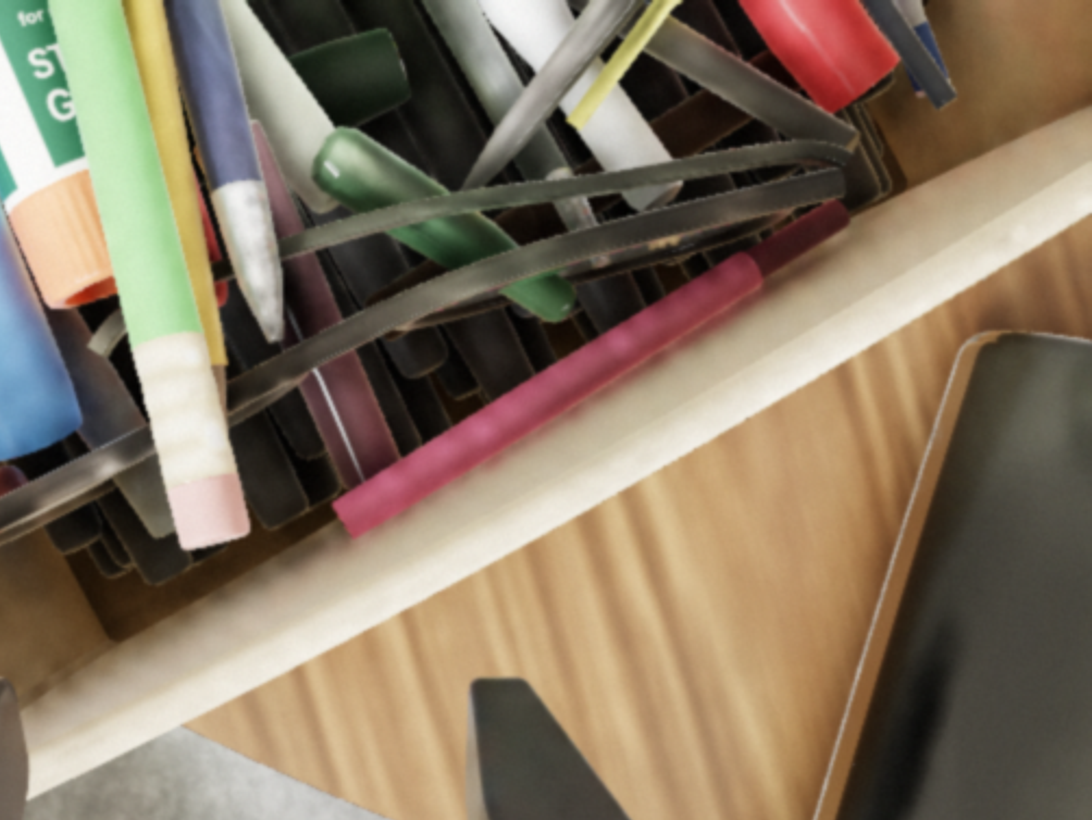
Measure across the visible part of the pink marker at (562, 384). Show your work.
Real size ≈ 9.0 cm
Edges: (341, 523), (845, 208)
Apparent size = sqrt((845 - 341)^2 + (523 - 208)^2) = 594 px
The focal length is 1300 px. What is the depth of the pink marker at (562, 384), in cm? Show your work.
Distance from the camera = focal length * real size / apparent size = 1300 * 9.0 / 594 = 19.7 cm
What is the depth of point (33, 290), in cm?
18.8
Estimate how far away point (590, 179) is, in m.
0.177
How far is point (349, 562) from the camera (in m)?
0.170
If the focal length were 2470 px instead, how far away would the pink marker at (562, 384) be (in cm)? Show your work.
Distance from the camera = focal length * real size / apparent size = 2470 * 9.0 / 594 = 37.4 cm
